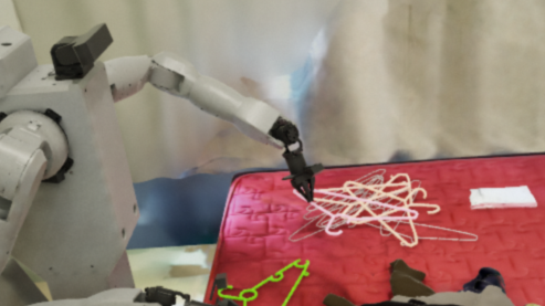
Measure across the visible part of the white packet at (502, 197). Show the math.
Real size ≈ 20.3 cm
Endpoints: (469, 199), (532, 196)
Apparent size = √((532 - 469)² + (199 - 196)²) = 63 px
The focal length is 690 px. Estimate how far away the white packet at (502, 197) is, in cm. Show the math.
Distance = focal length · real size / apparent size = 690 · 20.3 / 63 = 222.3 cm
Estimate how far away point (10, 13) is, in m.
2.28
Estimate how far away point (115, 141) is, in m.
1.65
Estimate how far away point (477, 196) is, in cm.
230.6
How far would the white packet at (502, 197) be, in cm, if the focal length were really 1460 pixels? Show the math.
Distance = focal length · real size / apparent size = 1460 · 20.3 / 63 = 470.4 cm
